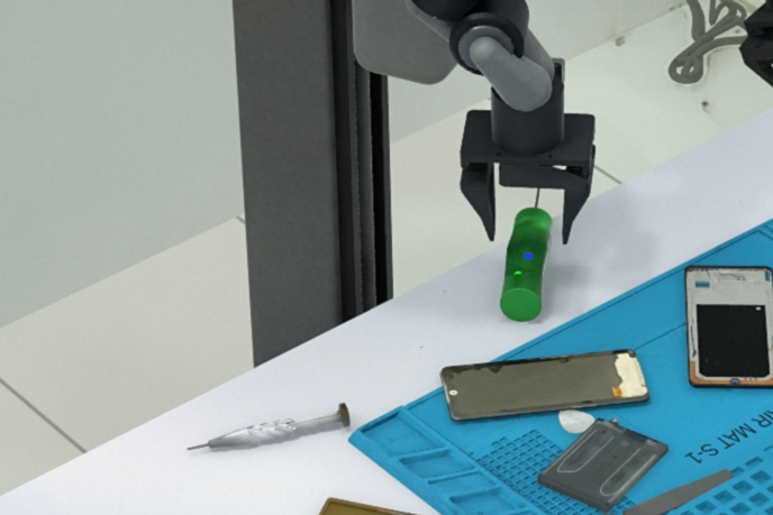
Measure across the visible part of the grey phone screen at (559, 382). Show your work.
True size ≈ 15.6 cm
Endpoints: (445, 394), (642, 375)
Size in the image = √((642 − 445)² + (394 − 375)²) = 198 px
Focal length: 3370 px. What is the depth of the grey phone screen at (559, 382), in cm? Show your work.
Depth = focal length × true size / size in the image = 3370 × 15.6 / 198 = 265.5 cm
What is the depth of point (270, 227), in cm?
322.6
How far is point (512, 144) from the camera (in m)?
2.629
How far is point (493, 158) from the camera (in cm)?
263.2
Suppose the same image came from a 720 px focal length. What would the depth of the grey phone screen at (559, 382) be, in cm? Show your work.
Depth = focal length × true size / size in the image = 720 × 15.6 / 198 = 56.7 cm
